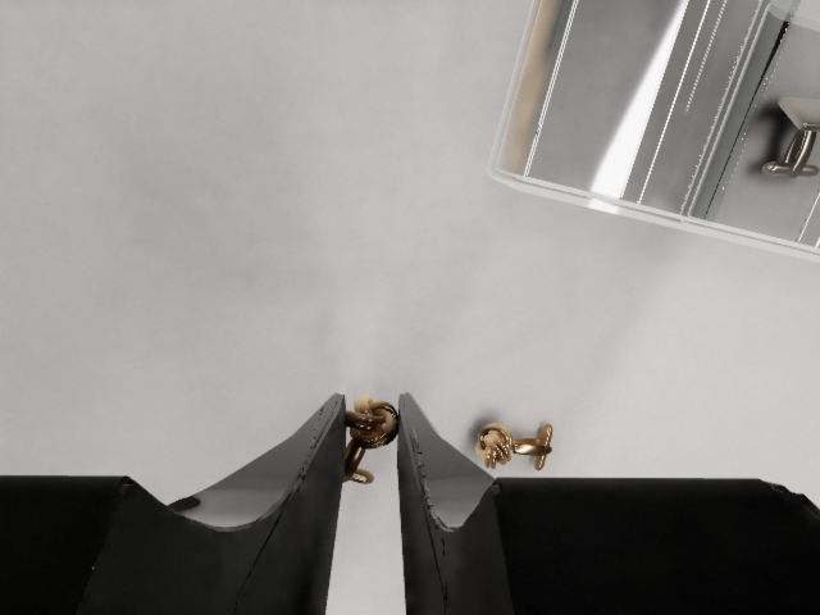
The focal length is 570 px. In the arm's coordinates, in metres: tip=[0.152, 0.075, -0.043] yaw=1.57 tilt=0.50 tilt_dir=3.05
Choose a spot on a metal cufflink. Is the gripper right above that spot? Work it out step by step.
Metal cufflink: at (803, 110)
Spot straight below the gripper: (369, 331)
Gap right in the picture ≈ 0.122 m
Gap up in the picture ≈ 0.069 m
Picture right, in the arm's axes = (cos(yaw), sin(yaw)) = (cos(1.57), sin(1.57)) = (0.001, 1.000)
Picture up, in the arm's axes = (-sin(yaw), cos(yaw)) = (-1.000, 0.001)
Move = gap right * picture right + gap up * picture up = 0.122 * (0.001, 1.000) + 0.069 * (-1.000, 0.001) = (-0.069, 0.122) m
Target = tip + move = (0.152, 0.075) + (-0.069, 0.122) = (0.083, 0.197) m
Distance to move = sqrt((-0.069)^2 + 0.122^2) = 0.140 m
Lined up (within 0.02 m)? 0.140 >= 0.02, so no
